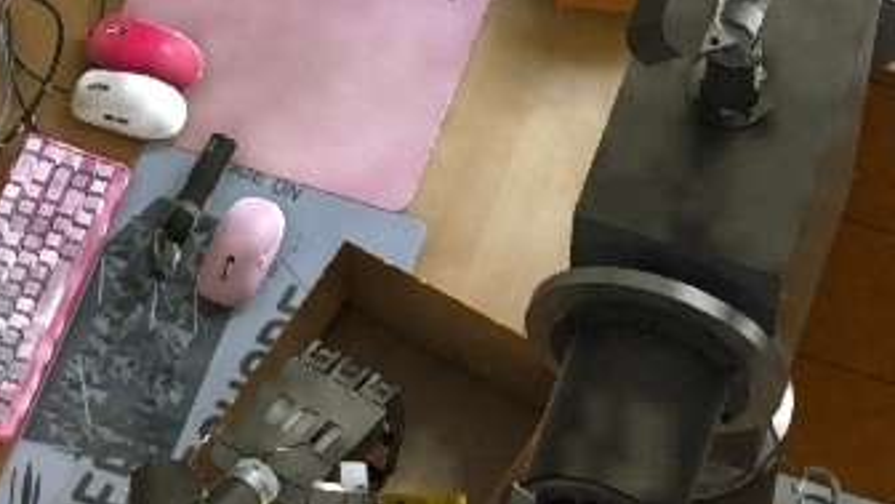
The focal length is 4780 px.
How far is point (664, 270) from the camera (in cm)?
380.5
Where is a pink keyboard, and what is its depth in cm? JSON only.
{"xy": [35, 225], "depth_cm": 466.3}
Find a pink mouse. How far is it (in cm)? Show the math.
Pixel: (249, 233)
Opposite edges: (215, 301), (266, 200)
Size in pixels = √((266 - 215)² + (301 - 200)²) = 113 px
Real size ≈ 11.6 cm
Depth = focal length · real size / size in pixels = 4780 · 11.6 / 113 = 490.7 cm
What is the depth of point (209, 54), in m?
4.786
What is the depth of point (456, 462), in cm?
453.6
